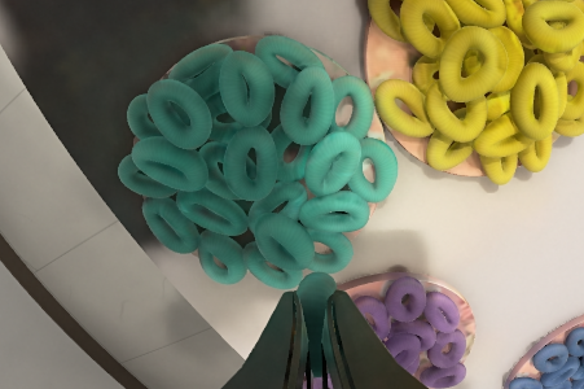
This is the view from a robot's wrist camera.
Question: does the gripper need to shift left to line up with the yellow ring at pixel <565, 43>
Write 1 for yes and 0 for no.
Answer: 0

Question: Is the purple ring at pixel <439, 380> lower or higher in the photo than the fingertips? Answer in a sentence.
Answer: The purple ring at pixel <439, 380> is lower in the photo.

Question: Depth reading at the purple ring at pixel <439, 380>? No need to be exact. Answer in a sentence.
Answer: The z-distance from the camera to the purple ring at pixel <439, 380> is 8 inches.

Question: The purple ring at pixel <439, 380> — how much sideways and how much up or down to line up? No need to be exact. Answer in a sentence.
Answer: Lining the jaws up with the purple ring at pixel <439, 380> requires a translation of 3 inches right and 5 inches down.

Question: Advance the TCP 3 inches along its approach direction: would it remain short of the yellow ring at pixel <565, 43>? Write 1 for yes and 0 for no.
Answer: 0

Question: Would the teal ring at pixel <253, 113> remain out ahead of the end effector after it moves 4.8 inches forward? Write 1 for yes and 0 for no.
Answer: 0

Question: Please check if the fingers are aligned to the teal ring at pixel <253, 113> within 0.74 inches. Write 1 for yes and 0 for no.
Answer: 0

